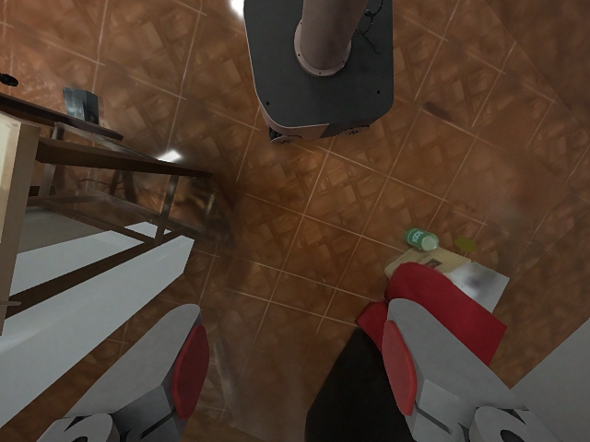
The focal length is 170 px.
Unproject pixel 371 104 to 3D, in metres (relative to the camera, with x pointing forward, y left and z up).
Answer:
(0.630, -0.278, 0.426)

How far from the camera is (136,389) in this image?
6.3cm

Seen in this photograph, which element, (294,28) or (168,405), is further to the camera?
(294,28)

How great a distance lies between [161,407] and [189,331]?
2.6 cm

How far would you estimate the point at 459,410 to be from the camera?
0.191ft

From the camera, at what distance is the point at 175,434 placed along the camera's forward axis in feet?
0.23

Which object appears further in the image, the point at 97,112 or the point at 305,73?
the point at 97,112

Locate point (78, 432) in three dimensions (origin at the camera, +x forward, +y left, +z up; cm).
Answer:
(5.1, 6.5, -6.3)

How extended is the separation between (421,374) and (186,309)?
0.12 metres

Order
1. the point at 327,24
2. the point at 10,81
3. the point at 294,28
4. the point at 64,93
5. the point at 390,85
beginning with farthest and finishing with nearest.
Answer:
the point at 64,93
the point at 390,85
the point at 294,28
the point at 327,24
the point at 10,81

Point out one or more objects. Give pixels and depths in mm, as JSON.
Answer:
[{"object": "green can", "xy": [428, 238], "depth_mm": 878}]

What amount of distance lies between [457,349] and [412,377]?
0.02 metres

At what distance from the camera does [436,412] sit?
0.06 meters

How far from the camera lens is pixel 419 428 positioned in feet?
0.23

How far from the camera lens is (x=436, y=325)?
84mm

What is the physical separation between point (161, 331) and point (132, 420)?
3.2 cm

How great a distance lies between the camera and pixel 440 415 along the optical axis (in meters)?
0.06

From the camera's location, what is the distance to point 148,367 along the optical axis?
0.07 m
